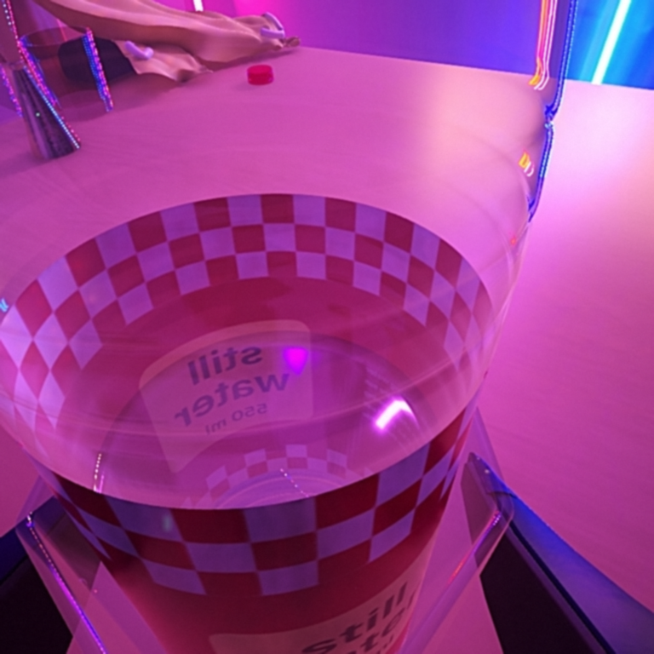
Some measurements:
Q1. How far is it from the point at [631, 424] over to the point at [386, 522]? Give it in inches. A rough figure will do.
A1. 9in

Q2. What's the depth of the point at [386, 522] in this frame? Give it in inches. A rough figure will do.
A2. 2in

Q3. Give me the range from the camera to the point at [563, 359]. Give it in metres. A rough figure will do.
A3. 0.25m

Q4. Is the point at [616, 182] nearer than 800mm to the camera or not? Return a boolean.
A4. True

